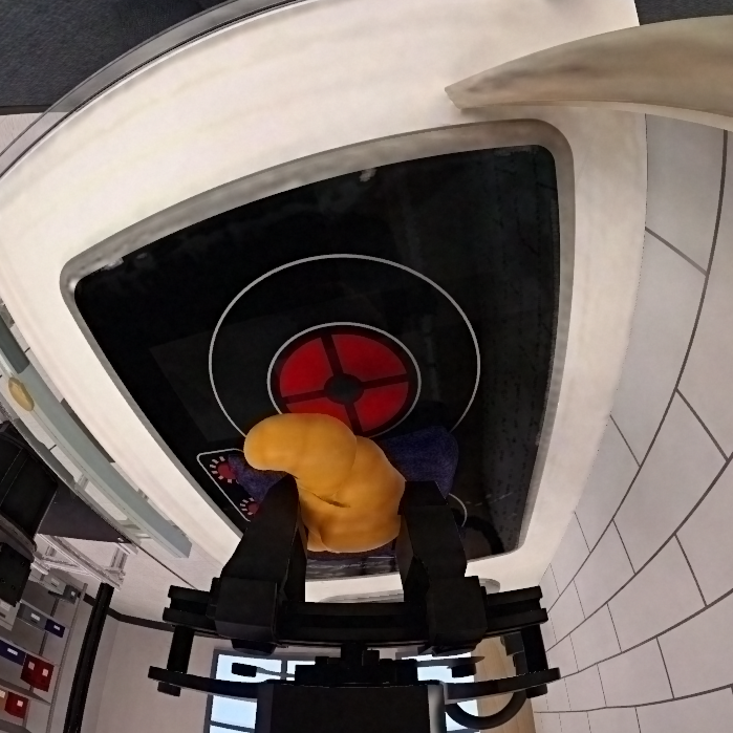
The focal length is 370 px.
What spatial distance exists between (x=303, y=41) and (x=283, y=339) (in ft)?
0.322

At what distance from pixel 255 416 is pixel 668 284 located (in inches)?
6.78

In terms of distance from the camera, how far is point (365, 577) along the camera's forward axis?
0.838ft

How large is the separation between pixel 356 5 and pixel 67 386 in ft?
0.648

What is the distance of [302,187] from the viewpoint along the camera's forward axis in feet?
0.320

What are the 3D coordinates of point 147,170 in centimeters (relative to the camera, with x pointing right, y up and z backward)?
(-6.9, 6.3, -9.3)

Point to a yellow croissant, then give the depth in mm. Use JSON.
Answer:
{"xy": [363, 476], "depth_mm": 91}

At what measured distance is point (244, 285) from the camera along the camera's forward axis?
0.115 metres

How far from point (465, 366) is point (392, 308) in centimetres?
3.8

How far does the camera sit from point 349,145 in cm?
9.3

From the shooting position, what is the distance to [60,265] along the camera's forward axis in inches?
4.22

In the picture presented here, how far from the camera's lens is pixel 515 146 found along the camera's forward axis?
9.0cm

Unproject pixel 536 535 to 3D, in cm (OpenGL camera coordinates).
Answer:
(12.8, -12.6, -23.8)

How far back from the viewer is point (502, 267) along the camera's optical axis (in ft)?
0.374

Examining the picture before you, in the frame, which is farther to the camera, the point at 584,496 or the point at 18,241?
the point at 584,496

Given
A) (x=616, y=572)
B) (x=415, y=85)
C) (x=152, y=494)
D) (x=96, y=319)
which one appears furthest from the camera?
(x=152, y=494)

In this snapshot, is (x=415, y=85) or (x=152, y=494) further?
(x=152, y=494)

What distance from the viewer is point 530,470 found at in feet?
0.590
